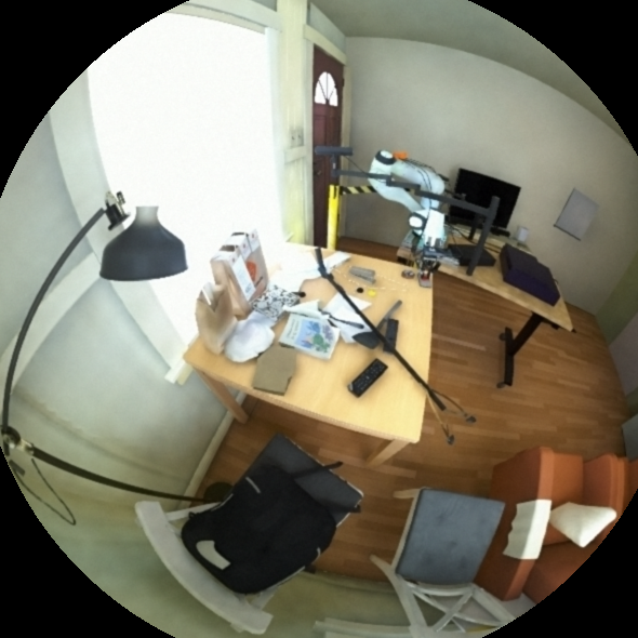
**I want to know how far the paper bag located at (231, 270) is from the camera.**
About 83.7 centimetres.

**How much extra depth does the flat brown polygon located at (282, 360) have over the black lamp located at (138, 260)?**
About 48.6 centimetres.

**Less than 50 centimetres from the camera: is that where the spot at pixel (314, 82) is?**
No.

